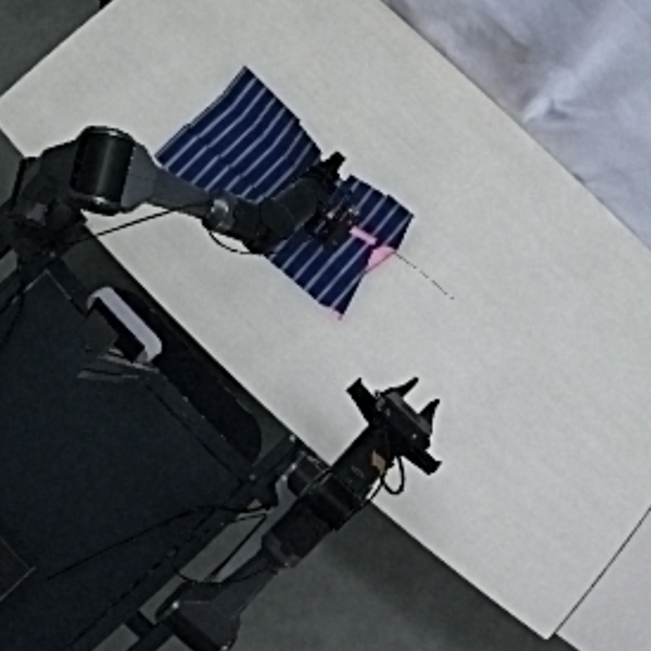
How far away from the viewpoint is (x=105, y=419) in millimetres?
1260

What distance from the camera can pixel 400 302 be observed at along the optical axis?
1.295 m

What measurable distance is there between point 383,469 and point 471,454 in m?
0.372

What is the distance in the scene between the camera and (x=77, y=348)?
0.723 m

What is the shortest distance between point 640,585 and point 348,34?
1191mm

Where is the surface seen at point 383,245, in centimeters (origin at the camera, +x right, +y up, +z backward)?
(10.1, 13.8, -129.5)

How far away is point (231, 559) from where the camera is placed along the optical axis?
101.9 cm

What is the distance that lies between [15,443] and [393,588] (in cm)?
113.1

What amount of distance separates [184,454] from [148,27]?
77.4cm

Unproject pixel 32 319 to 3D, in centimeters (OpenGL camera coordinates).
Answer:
(-51.5, -0.6, -126.0)

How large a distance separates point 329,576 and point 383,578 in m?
0.146

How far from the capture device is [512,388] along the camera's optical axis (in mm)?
1301

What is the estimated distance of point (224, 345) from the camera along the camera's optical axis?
125.7cm

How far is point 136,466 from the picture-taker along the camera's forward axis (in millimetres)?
1258

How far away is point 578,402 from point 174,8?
1.049 metres

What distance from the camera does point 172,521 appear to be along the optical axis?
1.250 meters

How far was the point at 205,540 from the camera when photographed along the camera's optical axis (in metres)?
1.236

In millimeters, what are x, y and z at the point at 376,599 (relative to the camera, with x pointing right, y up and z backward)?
(124, -752, -1960)
